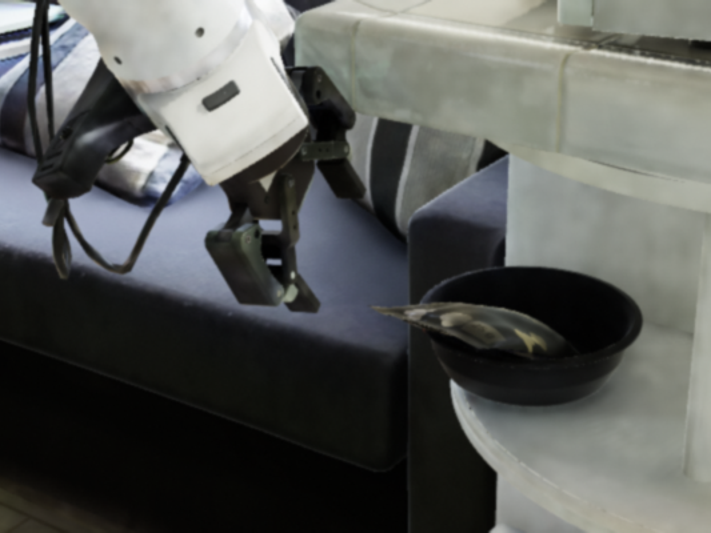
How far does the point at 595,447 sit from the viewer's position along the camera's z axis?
1.057 metres

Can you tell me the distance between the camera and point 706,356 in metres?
0.972

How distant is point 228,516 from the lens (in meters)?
1.880

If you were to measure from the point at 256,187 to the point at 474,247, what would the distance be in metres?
0.670

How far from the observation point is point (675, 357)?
1.184 metres

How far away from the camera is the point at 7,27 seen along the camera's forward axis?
222.3 centimetres

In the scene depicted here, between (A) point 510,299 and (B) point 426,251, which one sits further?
(B) point 426,251

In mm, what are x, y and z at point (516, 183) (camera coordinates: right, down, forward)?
(146, -75, 1279)

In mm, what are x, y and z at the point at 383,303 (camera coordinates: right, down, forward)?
(34, 44, 1701)

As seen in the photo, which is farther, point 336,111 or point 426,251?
point 426,251

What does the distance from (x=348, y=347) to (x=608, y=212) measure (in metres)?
0.451

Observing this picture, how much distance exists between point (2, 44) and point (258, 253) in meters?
1.517

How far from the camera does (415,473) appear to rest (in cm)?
163.2

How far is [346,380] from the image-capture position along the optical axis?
1597mm

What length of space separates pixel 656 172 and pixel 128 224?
1.182m

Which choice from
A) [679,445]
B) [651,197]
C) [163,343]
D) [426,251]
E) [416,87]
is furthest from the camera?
[163,343]

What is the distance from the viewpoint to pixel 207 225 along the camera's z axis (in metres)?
1.922

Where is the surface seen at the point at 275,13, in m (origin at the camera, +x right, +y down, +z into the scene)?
(-0.122, -0.384, 2.152)

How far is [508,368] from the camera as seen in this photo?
1.080 meters

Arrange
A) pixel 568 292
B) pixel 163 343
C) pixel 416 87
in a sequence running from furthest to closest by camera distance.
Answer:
pixel 163 343
pixel 568 292
pixel 416 87

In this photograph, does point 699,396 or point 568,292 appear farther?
point 568,292

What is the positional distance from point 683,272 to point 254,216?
504 mm

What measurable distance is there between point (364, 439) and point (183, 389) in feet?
0.867
